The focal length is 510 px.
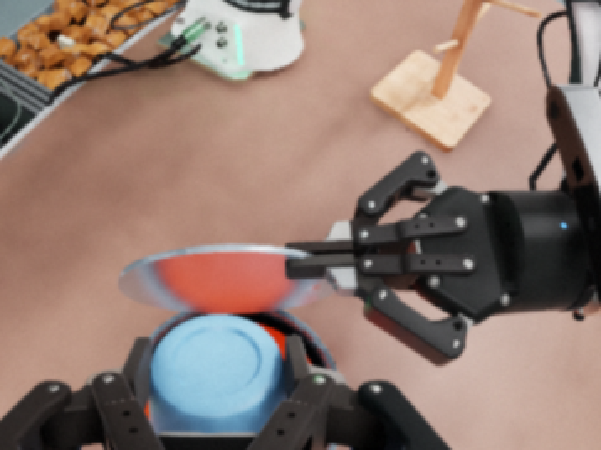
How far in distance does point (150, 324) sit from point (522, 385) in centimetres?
48.2

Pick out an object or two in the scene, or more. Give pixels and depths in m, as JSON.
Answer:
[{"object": "wooden mug tree", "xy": [433, 86], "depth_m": 0.777}]

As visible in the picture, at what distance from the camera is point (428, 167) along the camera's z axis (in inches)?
11.87

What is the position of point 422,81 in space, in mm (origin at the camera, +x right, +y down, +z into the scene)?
(202, -238, 805)

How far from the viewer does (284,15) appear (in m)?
0.710

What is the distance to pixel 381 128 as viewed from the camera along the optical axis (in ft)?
2.513

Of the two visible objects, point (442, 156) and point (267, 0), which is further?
point (442, 156)

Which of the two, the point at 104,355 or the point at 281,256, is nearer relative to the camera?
the point at 281,256

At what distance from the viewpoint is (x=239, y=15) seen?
0.702 m

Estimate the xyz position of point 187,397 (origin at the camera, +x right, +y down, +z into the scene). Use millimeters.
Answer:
(-43, 65, 181)

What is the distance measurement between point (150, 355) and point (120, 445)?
84mm

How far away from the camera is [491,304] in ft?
0.883

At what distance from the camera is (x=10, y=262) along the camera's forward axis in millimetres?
600

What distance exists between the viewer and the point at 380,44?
863 mm

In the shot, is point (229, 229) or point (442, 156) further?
point (442, 156)

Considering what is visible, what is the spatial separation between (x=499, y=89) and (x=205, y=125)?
516 millimetres

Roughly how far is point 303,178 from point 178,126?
20.1cm

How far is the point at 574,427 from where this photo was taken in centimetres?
57.6
